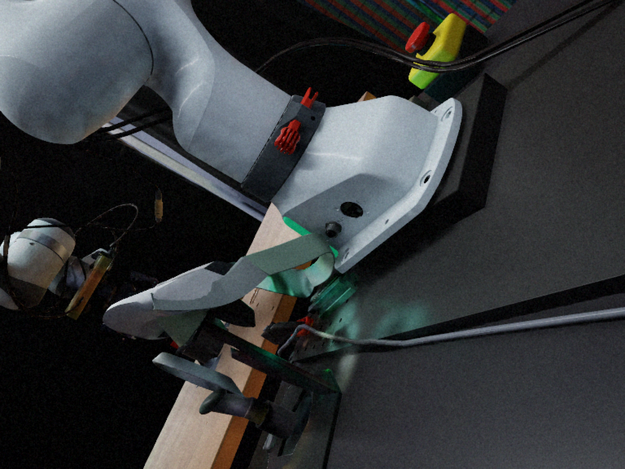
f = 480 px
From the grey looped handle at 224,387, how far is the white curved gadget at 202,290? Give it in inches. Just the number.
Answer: 5.6
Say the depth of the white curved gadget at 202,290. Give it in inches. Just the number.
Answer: 17.6
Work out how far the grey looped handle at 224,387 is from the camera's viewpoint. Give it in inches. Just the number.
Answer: 20.8
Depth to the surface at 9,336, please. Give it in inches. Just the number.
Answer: 51.9
